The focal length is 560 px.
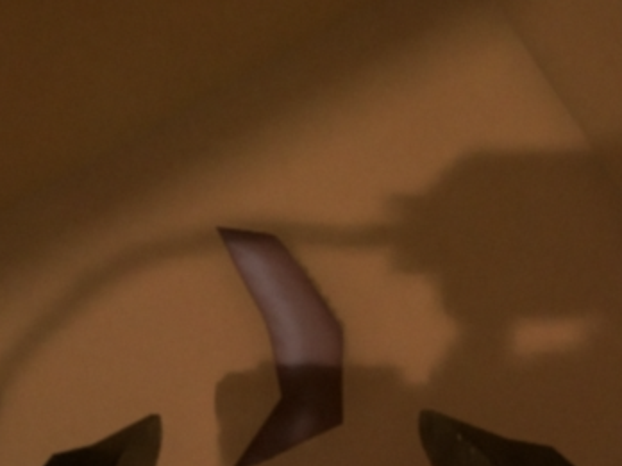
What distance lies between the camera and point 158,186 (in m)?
0.164

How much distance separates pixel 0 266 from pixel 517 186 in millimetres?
151

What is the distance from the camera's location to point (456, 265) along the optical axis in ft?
0.541

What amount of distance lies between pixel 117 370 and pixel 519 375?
0.369 feet

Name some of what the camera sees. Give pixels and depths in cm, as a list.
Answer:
- dark brown angular slab [304, 341]: 15.0 cm

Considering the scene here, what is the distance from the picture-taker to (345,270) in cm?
16.2

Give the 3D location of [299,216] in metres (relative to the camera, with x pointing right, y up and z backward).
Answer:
(-0.004, 0.004, -0.165)

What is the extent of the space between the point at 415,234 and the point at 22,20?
0.111 m

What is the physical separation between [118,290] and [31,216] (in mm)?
34

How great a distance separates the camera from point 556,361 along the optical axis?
0.161m

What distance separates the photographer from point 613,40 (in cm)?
15.2

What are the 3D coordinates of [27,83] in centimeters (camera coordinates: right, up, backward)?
(-6.1, 3.2, -11.9)

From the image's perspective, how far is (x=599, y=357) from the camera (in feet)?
0.531

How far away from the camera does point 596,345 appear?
6.41 inches

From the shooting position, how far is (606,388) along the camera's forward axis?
160mm
